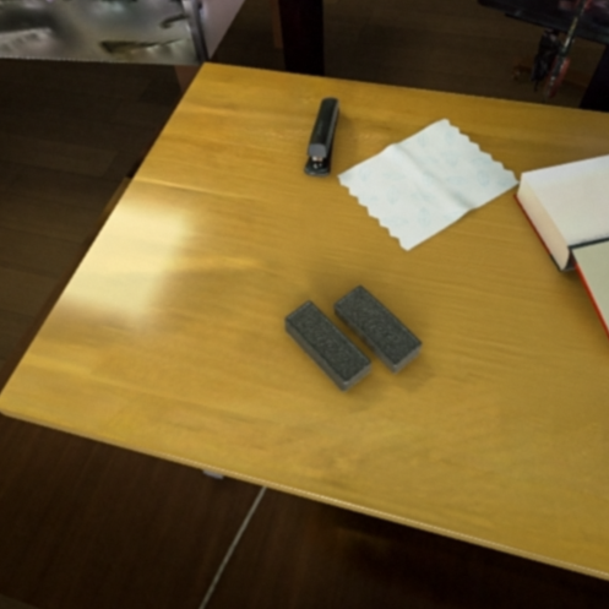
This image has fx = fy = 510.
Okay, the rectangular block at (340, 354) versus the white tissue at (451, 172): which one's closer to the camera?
rectangular block
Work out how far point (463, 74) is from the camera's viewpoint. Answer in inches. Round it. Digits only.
85
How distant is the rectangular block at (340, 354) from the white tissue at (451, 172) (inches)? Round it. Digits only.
16
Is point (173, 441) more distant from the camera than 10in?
Yep.
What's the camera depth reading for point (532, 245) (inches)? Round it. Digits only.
30
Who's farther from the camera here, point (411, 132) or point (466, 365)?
point (411, 132)
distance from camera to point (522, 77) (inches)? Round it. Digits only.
83
